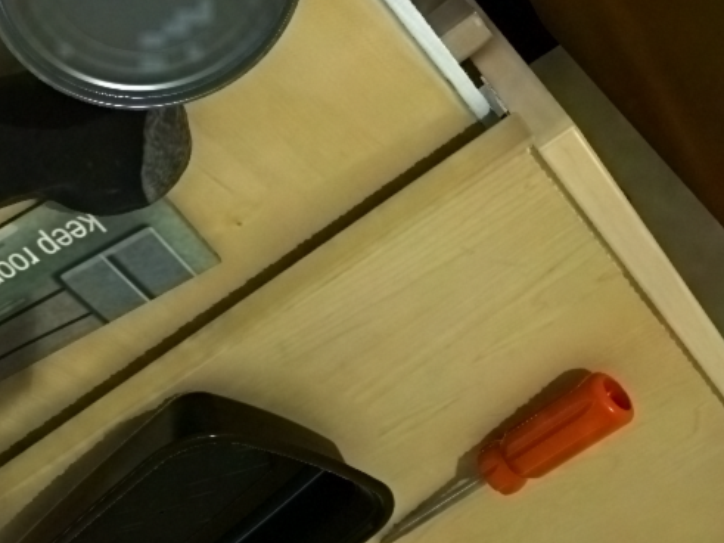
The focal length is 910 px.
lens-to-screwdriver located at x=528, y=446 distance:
0.51 m
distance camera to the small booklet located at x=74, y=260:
0.39 m
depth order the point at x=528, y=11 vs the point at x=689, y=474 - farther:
the point at x=528, y=11
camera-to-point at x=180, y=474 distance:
0.47 m
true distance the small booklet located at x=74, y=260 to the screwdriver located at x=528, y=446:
0.26 m
